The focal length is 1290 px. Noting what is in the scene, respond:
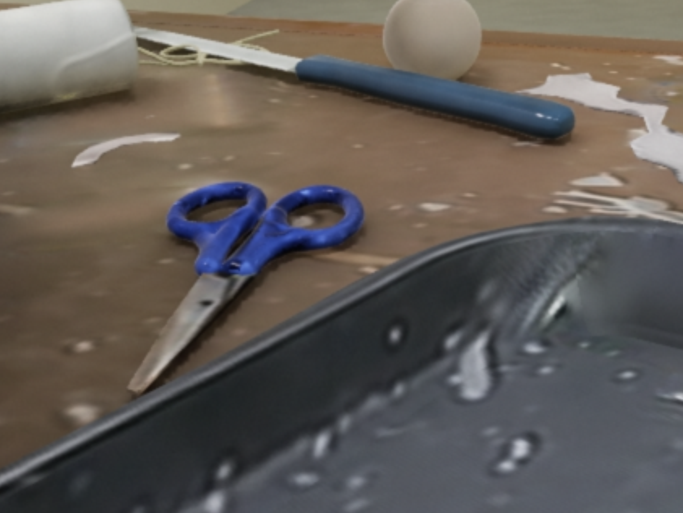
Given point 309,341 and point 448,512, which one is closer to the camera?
point 448,512

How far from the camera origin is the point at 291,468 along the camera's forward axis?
22.5 centimetres

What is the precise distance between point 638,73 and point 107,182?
196 millimetres

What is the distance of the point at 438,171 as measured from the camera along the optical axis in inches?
14.75

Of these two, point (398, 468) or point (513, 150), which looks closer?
point (398, 468)

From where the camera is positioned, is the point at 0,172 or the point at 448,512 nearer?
the point at 448,512

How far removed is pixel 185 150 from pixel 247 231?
0.080 metres

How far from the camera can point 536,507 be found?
0.700 feet

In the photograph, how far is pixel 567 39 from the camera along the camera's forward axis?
0.506 meters

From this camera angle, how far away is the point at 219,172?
1.257 feet

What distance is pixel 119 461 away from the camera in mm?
206

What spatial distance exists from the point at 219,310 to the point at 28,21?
19.0 centimetres

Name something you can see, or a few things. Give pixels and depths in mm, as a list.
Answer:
- knife [446, 101]: 414 mm
- blue scissors [213, 299]: 294 mm
- cream ball [448, 41]: 436 mm
- curved white scrap [91, 158]: 396 mm

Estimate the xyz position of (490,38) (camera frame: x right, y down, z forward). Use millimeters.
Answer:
(60, -87, 514)

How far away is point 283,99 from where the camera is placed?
1.474ft

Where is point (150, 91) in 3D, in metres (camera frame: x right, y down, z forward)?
(-0.069, -0.059, 0.467)

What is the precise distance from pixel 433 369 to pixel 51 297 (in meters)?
0.103

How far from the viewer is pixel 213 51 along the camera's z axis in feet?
1.625
